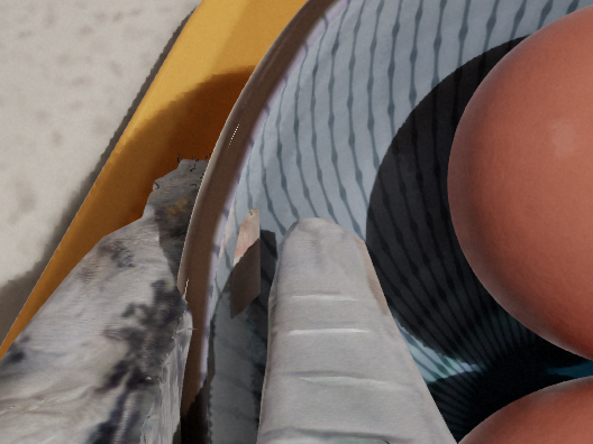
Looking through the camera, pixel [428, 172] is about 5.5 inches away.
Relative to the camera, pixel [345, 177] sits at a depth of 5.1 inches.
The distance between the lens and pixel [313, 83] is 4.3 inches.
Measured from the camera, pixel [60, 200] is 7.4 inches away.
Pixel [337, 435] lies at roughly 2.6 inches from the camera.
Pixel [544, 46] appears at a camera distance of 4.3 inches.
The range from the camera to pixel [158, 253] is 3.8 inches.
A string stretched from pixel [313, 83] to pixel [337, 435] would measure 2.1 inches.
